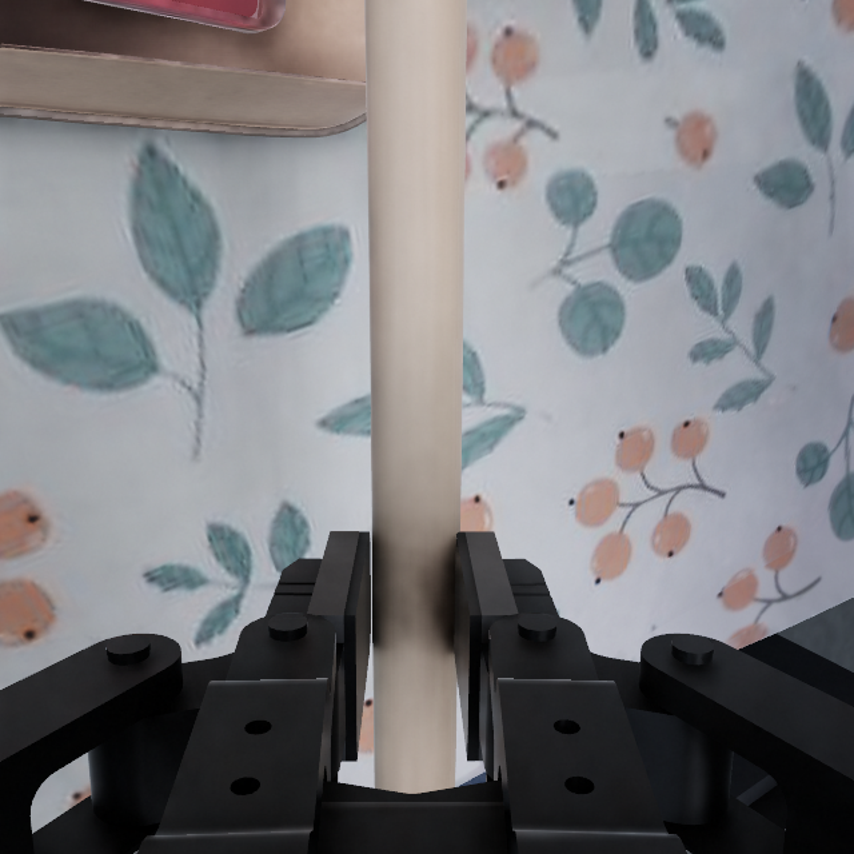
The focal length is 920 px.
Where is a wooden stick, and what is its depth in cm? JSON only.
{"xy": [415, 155], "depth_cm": 13.7}
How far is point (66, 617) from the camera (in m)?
0.290
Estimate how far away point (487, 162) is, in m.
0.326
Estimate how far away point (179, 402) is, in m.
0.293
